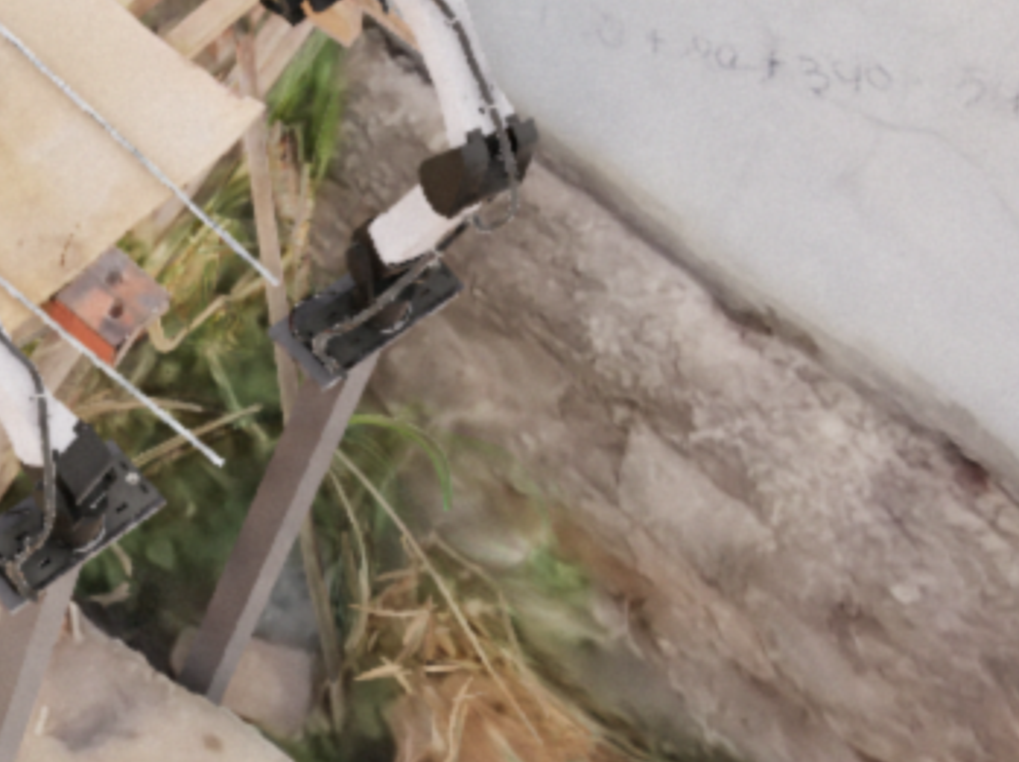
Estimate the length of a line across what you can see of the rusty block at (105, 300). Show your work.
Physical span ≈ 8.5 cm
Edge pixels: (78, 276), (134, 326)
Span in pixels = √((134 - 78)² + (326 - 276)²) = 75 px
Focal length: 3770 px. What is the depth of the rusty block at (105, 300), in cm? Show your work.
Distance = focal length × physical span / span in pixels = 3770 × 8.5 / 75 = 427.3 cm
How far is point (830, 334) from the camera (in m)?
4.980
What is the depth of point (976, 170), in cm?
456.5
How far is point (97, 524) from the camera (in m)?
4.049
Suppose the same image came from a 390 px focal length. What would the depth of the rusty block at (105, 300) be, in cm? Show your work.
Distance = focal length × physical span / span in pixels = 390 × 8.5 / 75 = 44.2 cm
